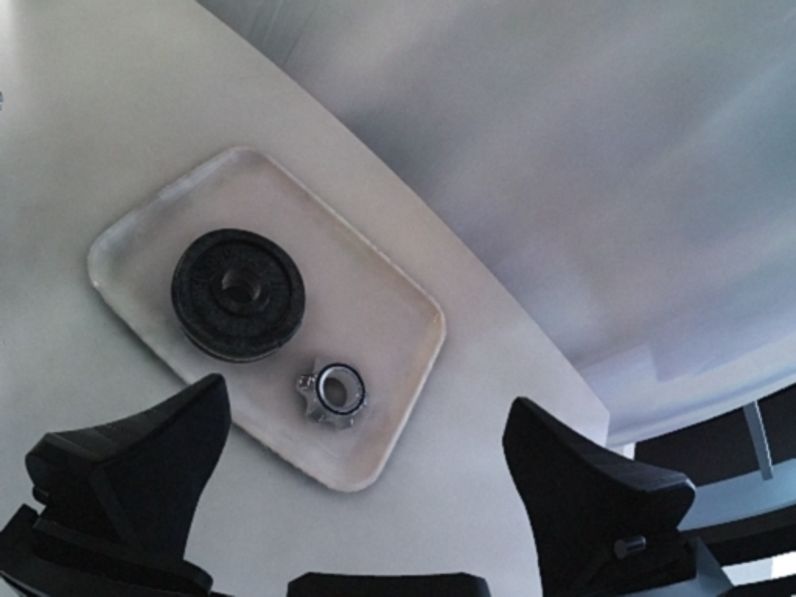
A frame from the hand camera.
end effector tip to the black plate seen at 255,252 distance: 16.8 centimetres
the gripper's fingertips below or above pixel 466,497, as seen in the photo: Above
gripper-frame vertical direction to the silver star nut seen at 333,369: Down
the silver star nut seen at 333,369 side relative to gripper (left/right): Left
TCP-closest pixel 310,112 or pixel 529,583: Pixel 529,583
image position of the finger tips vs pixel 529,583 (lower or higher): Higher
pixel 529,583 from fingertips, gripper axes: Right 14.4 centimetres; down 28.0 centimetres; forward 6.2 centimetres
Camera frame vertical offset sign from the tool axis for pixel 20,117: Up
